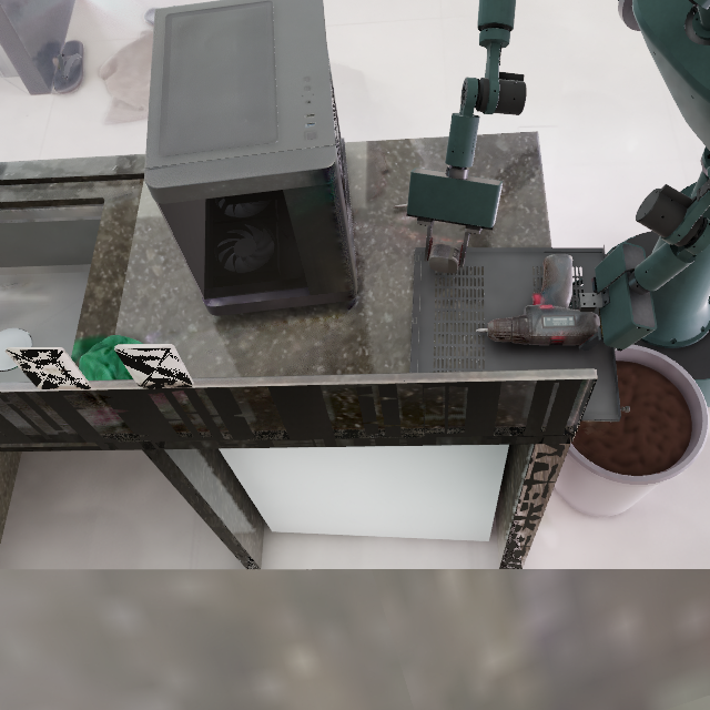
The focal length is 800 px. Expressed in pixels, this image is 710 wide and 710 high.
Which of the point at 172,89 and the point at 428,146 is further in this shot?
the point at 428,146

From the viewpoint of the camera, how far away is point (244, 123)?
1.175 meters

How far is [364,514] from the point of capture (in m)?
2.007

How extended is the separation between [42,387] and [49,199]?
2.093ft

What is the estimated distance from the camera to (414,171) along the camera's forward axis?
1.368 metres

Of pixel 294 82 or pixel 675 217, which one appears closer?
pixel 675 217

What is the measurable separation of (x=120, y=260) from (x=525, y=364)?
81.0 centimetres

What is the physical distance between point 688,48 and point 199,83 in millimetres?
770

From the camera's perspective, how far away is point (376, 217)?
1550 millimetres

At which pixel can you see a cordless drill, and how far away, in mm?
(577, 325), 1335 mm

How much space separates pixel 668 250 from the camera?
1.150 metres

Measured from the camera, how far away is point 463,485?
1764 millimetres

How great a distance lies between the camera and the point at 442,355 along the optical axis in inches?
54.88

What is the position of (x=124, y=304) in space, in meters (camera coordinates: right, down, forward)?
(-0.434, -0.095, 1.507)

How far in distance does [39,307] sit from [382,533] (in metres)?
1.038

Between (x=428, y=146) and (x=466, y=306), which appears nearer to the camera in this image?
(x=466, y=306)

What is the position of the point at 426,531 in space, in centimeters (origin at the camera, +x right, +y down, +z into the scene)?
(18.9, 46.7, 210.8)

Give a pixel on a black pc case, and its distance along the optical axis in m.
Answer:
(225, 200), 1.192 m

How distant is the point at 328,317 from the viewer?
4.763ft
